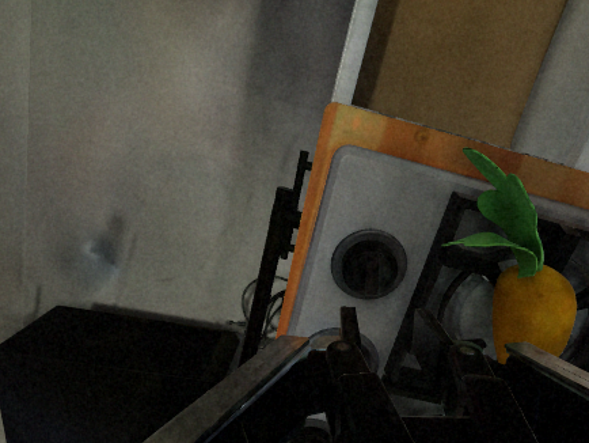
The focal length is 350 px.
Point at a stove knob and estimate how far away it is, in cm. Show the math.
Location: (372, 276)
Edge pixels: (340, 268), (397, 268)
Apparent span = 397 − 340 = 57 px
Actual span ≈ 3.6 cm
Depth = focal length × actual span ÷ apparent span = 350 × 3.6 ÷ 57 = 22.1 cm
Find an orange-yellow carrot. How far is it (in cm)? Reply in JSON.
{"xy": [548, 310], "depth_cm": 17.3}
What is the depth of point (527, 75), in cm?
29.3
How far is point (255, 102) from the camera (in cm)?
73.7
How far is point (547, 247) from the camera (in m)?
0.212
